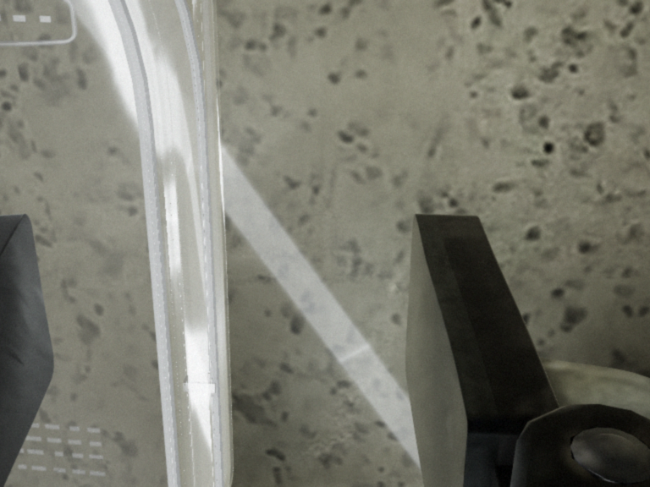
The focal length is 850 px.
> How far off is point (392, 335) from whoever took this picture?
183 mm
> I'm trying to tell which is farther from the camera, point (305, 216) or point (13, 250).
point (305, 216)
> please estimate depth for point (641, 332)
177 mm
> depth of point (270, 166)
170 mm
